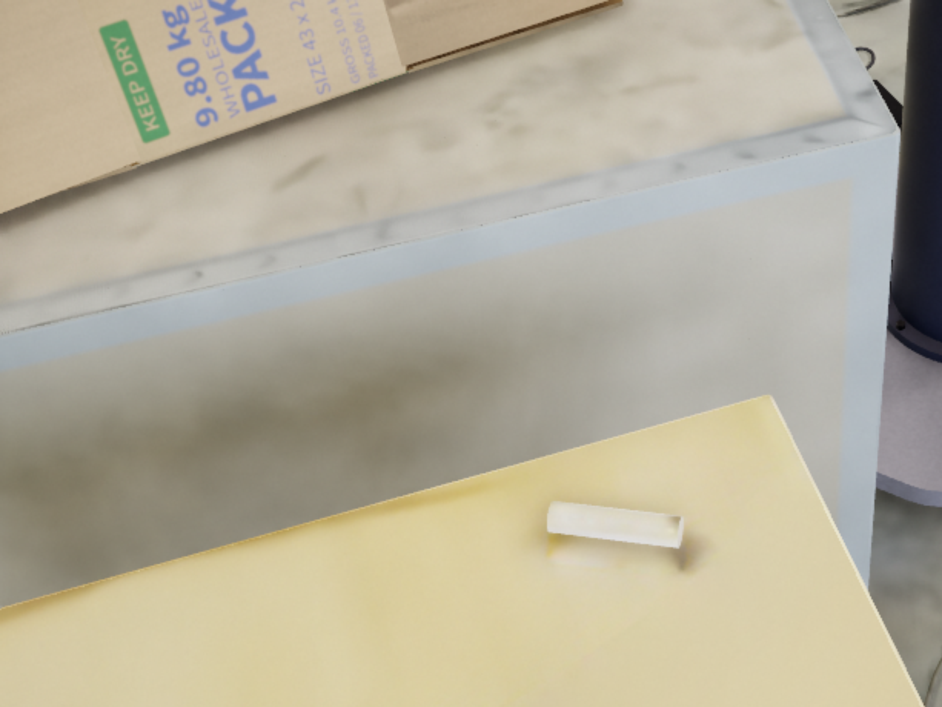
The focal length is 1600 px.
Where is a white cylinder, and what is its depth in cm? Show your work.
Pixel: (667, 526)
Opposite edges: (547, 515), (682, 532)
Size in pixels = √((682 − 547)² + (532 − 515)²) = 136 px
Physical size ≈ 6.0 cm
Distance = focal length × physical size ÷ size in pixels = 1600 × 6.0 ÷ 136 = 70.6 cm
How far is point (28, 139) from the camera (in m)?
0.878
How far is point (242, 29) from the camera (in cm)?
89.7
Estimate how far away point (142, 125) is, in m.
0.902
